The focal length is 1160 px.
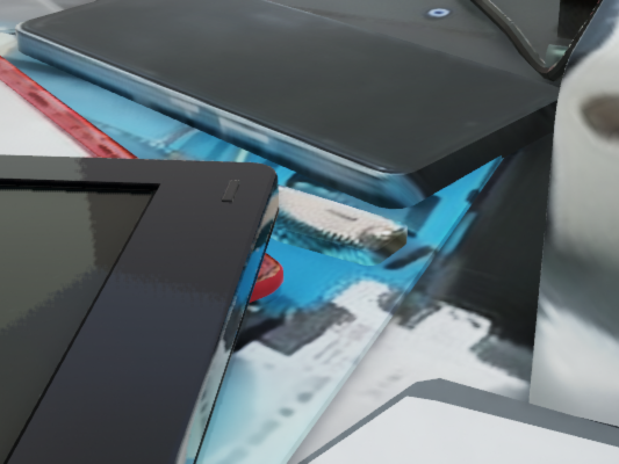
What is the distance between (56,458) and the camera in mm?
170

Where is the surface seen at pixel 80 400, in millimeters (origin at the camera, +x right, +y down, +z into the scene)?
(-36, 27, 183)

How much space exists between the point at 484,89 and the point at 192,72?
86mm

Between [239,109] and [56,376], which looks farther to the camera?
[239,109]

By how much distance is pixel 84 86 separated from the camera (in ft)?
1.173

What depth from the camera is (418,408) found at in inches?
8.05

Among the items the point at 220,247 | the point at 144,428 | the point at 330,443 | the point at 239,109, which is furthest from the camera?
the point at 239,109

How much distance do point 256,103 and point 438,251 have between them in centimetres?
7.8

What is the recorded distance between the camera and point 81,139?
312mm

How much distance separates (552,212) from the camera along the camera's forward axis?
19.0cm

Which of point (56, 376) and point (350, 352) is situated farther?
point (350, 352)

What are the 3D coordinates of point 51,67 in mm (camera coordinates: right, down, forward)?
(-83, -53, 371)

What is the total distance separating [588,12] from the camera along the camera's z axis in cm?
37.6

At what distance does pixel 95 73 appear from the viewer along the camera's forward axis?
0.355 m

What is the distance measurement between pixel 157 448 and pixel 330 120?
156mm

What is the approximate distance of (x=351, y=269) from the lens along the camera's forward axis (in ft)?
0.867

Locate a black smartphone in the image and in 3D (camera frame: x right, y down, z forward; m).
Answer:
(204, 52), at (-0.032, -0.055, 0.358)

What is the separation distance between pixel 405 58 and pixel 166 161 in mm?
114
